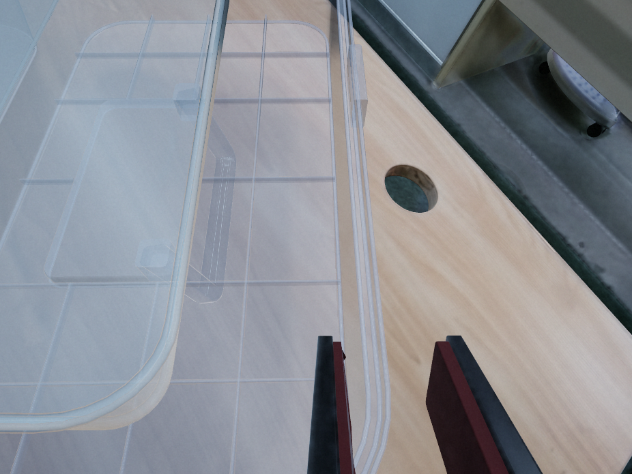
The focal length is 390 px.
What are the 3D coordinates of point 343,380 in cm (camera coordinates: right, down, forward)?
(0.6, 3.1, 8.3)

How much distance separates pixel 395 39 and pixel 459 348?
5.452 feet

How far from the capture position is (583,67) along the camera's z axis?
1.07m

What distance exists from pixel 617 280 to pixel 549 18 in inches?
31.69

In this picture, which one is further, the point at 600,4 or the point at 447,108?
the point at 447,108

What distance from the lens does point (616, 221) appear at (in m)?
1.36

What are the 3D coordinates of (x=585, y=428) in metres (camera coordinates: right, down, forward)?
(0.187, 0.133, 0.272)

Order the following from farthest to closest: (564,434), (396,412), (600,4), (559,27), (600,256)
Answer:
1. (600,256)
2. (559,27)
3. (600,4)
4. (564,434)
5. (396,412)

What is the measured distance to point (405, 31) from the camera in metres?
1.48

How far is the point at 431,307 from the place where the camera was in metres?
0.28

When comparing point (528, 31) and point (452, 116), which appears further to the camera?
point (528, 31)

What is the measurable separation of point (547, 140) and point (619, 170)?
316 mm

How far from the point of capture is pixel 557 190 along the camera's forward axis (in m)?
1.35

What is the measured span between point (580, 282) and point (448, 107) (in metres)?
1.22

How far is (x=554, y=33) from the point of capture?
108.9 centimetres

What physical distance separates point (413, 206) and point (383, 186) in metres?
0.84

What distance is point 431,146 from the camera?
37.1 centimetres

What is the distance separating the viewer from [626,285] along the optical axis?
1.22 meters

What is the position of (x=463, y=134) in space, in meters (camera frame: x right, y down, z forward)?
(0.512, -0.353, 1.362)

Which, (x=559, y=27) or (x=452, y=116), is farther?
(x=452, y=116)

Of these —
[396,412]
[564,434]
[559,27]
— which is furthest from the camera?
[559,27]

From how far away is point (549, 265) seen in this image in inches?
13.30

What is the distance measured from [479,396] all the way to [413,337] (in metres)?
0.20
